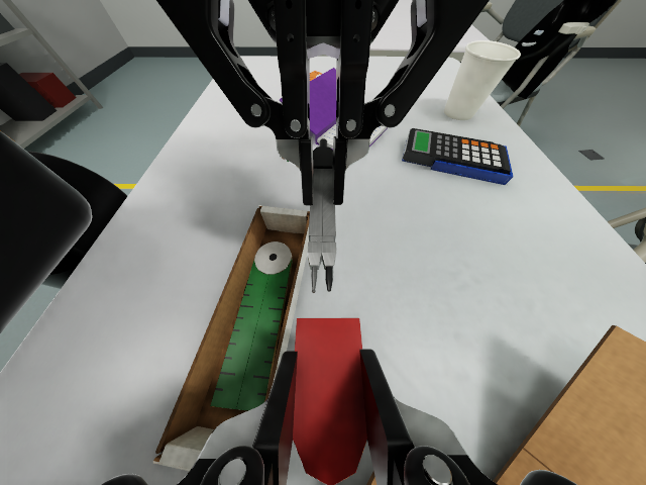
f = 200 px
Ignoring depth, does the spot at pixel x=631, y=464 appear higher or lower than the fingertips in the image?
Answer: Lower.
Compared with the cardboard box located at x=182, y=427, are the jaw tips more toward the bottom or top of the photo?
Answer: Top.
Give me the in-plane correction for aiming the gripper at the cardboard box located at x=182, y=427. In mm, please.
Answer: Left by 93 mm, then down by 68 mm.
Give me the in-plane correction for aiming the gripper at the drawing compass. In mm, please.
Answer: Left by 3 mm, then up by 87 mm.
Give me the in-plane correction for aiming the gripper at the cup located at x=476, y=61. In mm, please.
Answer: Right by 221 mm, then up by 300 mm.
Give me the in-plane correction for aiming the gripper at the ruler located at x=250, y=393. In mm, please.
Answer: Left by 55 mm, then down by 60 mm.
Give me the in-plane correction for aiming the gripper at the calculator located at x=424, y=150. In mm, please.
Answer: Right by 141 mm, then up by 169 mm.
